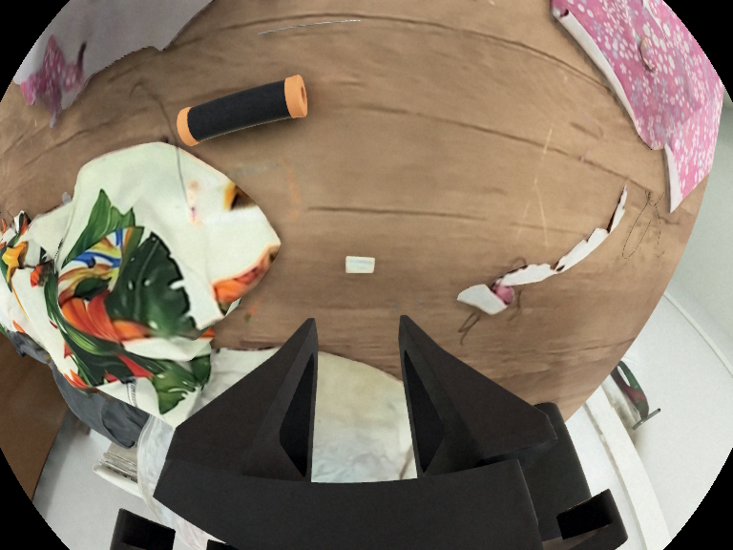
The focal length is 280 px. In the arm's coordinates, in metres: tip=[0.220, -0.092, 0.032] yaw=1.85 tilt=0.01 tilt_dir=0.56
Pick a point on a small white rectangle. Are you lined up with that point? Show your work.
Small white rectangle: at (363, 263)
Spot straight below the gripper: (355, 270)
Gap right in the picture ≈ 0.004 m
Gap up in the picture ≈ 0.005 m
Picture right, in the arm's axes = (cos(yaw), sin(yaw)) = (cos(1.85), sin(1.85)) = (-0.276, 0.961)
Picture up, in the arm's axes = (-sin(yaw), cos(yaw)) = (-0.961, -0.276)
Move = gap right × picture right + gap up × picture up = 0.004 × (-0.276, 0.961) + 0.005 × (-0.961, -0.276) = (-0.006, 0.002) m
New position = tip + move = (0.220, -0.092) + (-0.006, 0.002) = (0.214, -0.090) m
Distance to move = √((-0.006)² + 0.002²) = 0.006 m
Lined up (within 0.02 m)? 0.006 < 0.02, so yes
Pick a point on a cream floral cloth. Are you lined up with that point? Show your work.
Cream floral cloth: at (161, 243)
Spot straight below the gripper: (355, 270)
Gap right in the picture ≈ -0.102 m
Gap up in the picture ≈ 0.033 m
Picture right, in the arm's axes = (cos(yaw), sin(yaw)) = (cos(1.85), sin(1.85)) = (-0.276, 0.961)
Picture up, in the arm's axes = (-sin(yaw), cos(yaw)) = (-0.961, -0.276)
Move = gap right × picture right + gap up × picture up = -0.102 × (-0.276, 0.961) + 0.033 × (-0.961, -0.276) = (-0.004, -0.107) m
New position = tip + move = (0.220, -0.092) + (-0.004, -0.107) = (0.216, -0.199) m
Distance to move = √((-0.004)² + (-0.107)²) = 0.107 m
Lined up (within 0.02 m)? 0.107 ≥ 0.02, so no
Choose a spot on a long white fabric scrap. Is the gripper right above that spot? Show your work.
Long white fabric scrap: at (503, 294)
Spot straight below the gripper: (355, 270)
Gap right in the picture ≈ 0.094 m
Gap up in the picture ≈ -0.019 m
Picture right, in the arm's axes = (cos(yaw), sin(yaw)) = (cos(1.85), sin(1.85)) = (-0.276, 0.961)
Picture up, in the arm's axes = (-sin(yaw), cos(yaw)) = (-0.961, -0.276)
Move = gap right × picture right + gap up × picture up = 0.094 × (-0.276, 0.961) + (-0.019) × (-0.961, -0.276) = (-0.008, 0.096) m
New position = tip + move = (0.220, -0.092) + (-0.008, 0.096) = (0.212, 0.004) m
Distance to move = √((-0.008)² + 0.096²) = 0.096 m
Lined up (within 0.02 m)? 0.096 ≥ 0.02, so no
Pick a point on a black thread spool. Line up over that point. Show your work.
Black thread spool: at (261, 102)
Spot straight below the gripper: (355, 270)
Gap right in the picture ≈ -0.036 m
Gap up in the picture ≈ 0.091 m
Picture right, in the arm's axes = (cos(yaw), sin(yaw)) = (cos(1.85), sin(1.85)) = (-0.276, 0.961)
Picture up, in the arm's axes = (-sin(yaw), cos(yaw)) = (-0.961, -0.276)
Move = gap right × picture right + gap up × picture up = -0.036 × (-0.276, 0.961) + 0.091 × (-0.961, -0.276) = (-0.078, -0.060) m
New position = tip + move = (0.220, -0.092) + (-0.078, -0.060) = (0.142, -0.152) m
Distance to move = √((-0.078)² + (-0.060)²) = 0.098 m
Lined up already (within 0.02 m)? 0.098 ≥ 0.02, so no
